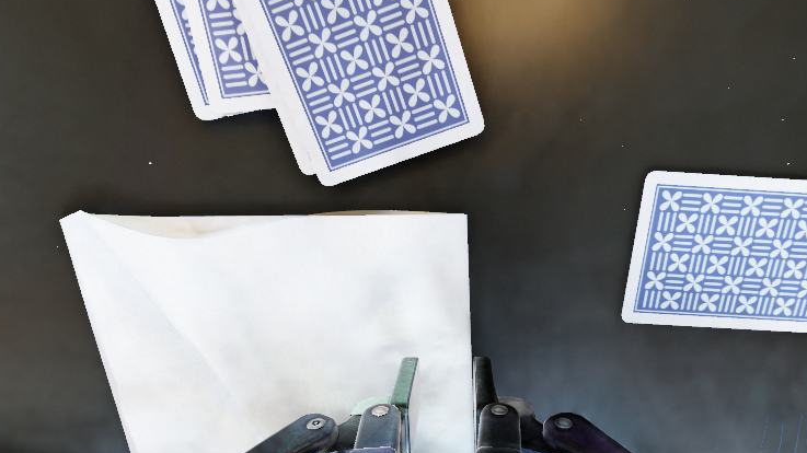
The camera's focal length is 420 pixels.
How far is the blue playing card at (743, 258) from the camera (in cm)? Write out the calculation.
Physical size ≈ 6.4 cm
Endpoints: (739, 329), (749, 177)
Apparent size = √((749 - 739)² + (329 - 177)²) = 152 px
Distance = focal length · physical size / apparent size = 420 · 6.4 / 152 = 17.7 cm
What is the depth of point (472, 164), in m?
0.17
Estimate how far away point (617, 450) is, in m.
0.11
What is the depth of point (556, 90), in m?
0.16
